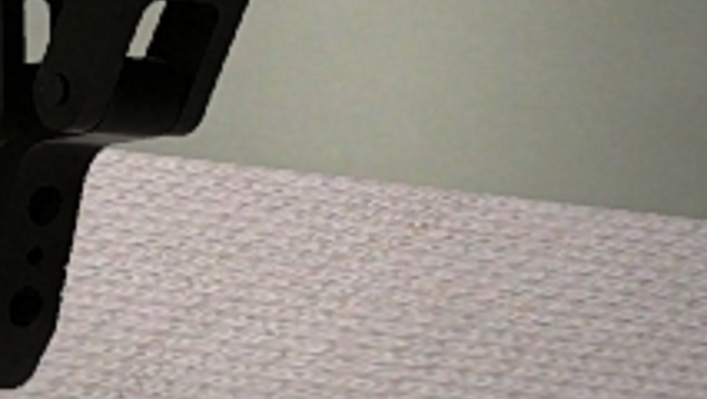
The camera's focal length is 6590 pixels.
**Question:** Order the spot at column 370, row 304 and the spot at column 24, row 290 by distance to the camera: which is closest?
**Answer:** spot at column 24, row 290

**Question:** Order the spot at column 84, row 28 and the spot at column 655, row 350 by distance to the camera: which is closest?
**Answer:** spot at column 84, row 28

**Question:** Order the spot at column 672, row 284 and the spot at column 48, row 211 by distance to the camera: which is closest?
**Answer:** spot at column 48, row 211

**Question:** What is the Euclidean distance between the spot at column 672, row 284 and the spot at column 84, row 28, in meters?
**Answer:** 0.60

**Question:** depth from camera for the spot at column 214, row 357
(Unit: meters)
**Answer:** 1.49

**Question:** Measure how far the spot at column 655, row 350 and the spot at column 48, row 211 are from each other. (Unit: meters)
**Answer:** 0.52

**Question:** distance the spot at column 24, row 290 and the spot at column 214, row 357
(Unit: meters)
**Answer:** 0.49

